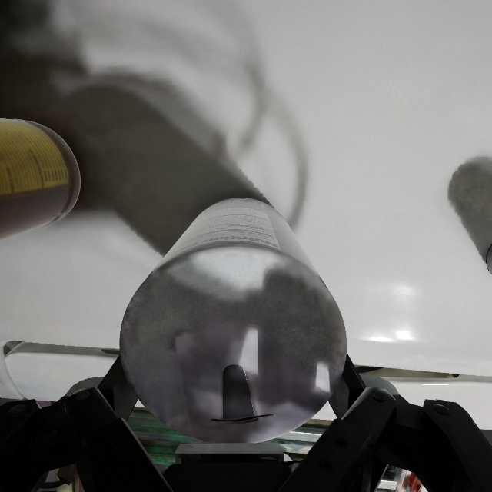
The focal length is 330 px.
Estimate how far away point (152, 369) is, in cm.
12.5
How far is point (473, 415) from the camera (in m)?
0.355
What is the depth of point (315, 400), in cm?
12.9
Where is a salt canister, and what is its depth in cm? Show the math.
Pixel: (187, 357)
Edges: (166, 425), (306, 255)
Apparent size = √((306 − 166)² + (425 − 255)²) = 220 px
Real size ≈ 8.7 cm
Distance from the camera = focal length × real size / apparent size = 330 × 8.7 / 220 = 13.0 cm
